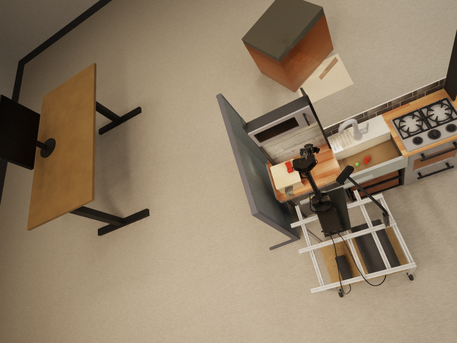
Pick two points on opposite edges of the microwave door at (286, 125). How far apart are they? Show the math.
True size ~ 31.6 cm
Endpoints: (253, 141), (312, 113)
Apparent size = sqrt((312 - 253)**2 + (141 - 113)**2) = 65 px
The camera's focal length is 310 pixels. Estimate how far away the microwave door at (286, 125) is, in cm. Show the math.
Distance from the camera = focal length * true size / apparent size = 310 * 31.6 / 65 = 150.7 cm
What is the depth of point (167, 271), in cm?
265.4
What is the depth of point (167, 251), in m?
2.73
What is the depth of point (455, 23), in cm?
226.5
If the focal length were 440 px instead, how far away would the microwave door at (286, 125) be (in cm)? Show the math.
Distance from the camera = focal length * true size / apparent size = 440 * 31.6 / 65 = 213.9 cm
